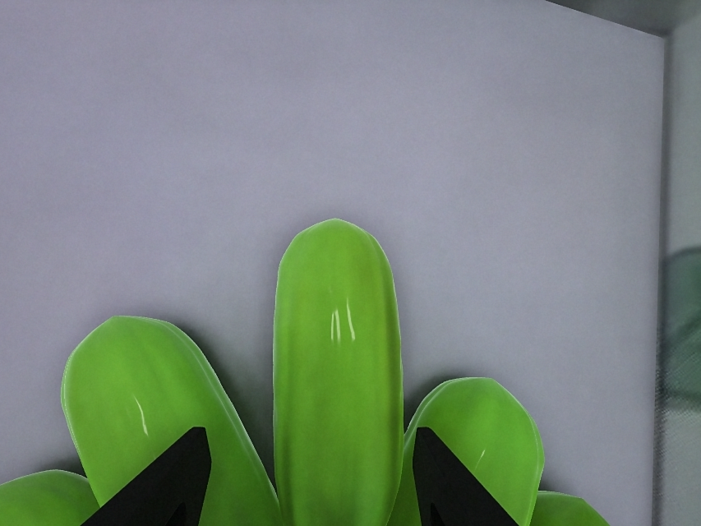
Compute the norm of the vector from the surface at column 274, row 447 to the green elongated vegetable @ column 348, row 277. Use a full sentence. The vector from the surface at column 274, row 447 to the green elongated vegetable @ column 348, row 277 has a length of 6.5 cm.
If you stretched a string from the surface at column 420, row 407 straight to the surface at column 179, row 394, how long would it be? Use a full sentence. The vector from the surface at column 420, row 407 to the surface at column 179, row 394 has a length of 9.1 cm.
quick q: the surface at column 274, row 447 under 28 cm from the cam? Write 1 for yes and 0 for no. 1
